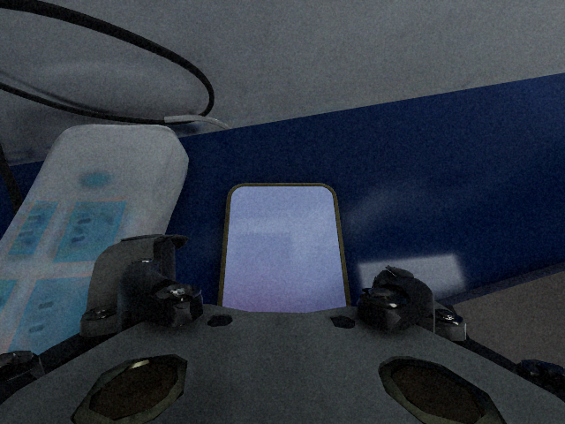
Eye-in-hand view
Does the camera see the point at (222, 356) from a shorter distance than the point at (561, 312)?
Yes

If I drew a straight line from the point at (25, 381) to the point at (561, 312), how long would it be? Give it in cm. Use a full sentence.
A straight line from the point at (25, 381) to the point at (561, 312) would be 19.6cm long.

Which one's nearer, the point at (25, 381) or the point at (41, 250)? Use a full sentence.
Comparing the point at (25, 381) and the point at (41, 250), the smaller distance from the camera belongs to the point at (25, 381).

